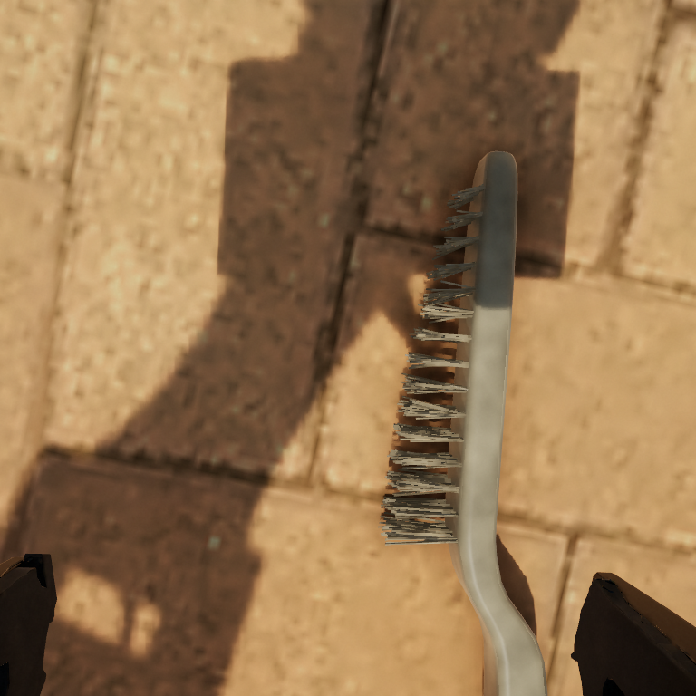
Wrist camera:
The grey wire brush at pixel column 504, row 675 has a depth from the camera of 224 mm.
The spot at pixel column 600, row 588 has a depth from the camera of 84 mm.
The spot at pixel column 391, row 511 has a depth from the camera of 221 mm.
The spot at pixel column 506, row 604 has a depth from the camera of 223 mm.
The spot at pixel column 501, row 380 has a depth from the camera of 220 mm.
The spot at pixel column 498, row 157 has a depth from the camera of 223 mm.
